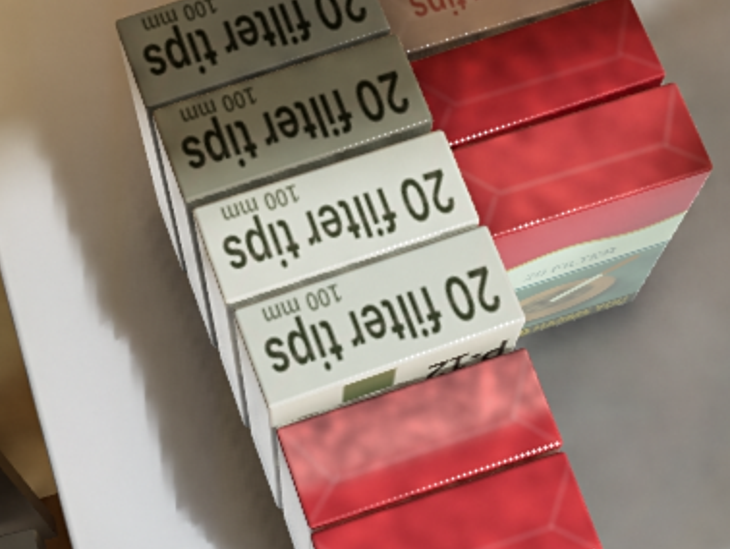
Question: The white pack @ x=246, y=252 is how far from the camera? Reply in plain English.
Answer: The depth at the white pack @ x=246, y=252 is 0.311 m.

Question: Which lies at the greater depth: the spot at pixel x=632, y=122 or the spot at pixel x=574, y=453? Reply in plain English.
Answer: Measured from the camera, the farther of the spot at pixel x=632, y=122 and the spot at pixel x=574, y=453 is the spot at pixel x=574, y=453.

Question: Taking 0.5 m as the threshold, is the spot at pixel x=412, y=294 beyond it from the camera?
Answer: Nope

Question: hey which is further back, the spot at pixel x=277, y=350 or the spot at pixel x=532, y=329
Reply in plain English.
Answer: From the camera's viewpoint, the farther of the spot at pixel x=277, y=350 and the spot at pixel x=532, y=329 is the spot at pixel x=532, y=329.

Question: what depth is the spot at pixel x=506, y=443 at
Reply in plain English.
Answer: In camera coordinates, the spot at pixel x=506, y=443 has a depth of 0.312 m.

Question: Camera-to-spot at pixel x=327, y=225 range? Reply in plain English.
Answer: The camera is separated from the spot at pixel x=327, y=225 by 0.314 m.

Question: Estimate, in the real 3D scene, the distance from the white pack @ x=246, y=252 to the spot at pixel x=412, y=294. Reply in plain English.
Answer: A string stretched from the white pack @ x=246, y=252 to the spot at pixel x=412, y=294 would measure 0.035 m.

